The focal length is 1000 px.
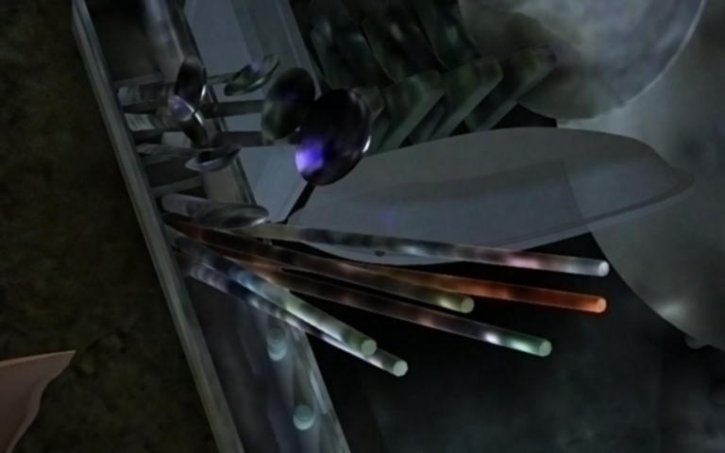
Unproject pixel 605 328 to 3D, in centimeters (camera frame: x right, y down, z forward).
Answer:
(15.7, 6.6, 64.7)

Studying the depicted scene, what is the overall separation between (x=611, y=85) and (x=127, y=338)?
0.307 metres

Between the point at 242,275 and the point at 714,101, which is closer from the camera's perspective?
the point at 242,275

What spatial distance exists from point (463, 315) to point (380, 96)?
0.158m

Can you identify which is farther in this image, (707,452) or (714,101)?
(707,452)

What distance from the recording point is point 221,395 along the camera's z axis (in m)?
0.481

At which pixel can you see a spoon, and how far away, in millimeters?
(196, 135), 464 millimeters

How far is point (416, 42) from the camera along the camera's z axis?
62.8cm

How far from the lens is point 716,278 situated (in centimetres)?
58.7

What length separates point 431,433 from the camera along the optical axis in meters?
0.585

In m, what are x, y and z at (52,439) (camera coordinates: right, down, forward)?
(-0.167, 0.114, 0.537)

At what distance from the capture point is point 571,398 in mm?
622

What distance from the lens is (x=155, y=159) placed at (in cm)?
55.8

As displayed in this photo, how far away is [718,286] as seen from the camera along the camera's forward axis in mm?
586

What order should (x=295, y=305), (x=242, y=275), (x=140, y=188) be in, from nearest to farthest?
(x=295, y=305) → (x=242, y=275) → (x=140, y=188)

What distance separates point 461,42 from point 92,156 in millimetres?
241

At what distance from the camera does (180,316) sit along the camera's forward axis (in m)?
0.515

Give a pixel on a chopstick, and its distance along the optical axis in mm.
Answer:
(411, 310), 359 mm

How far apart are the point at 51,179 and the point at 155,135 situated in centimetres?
7.2
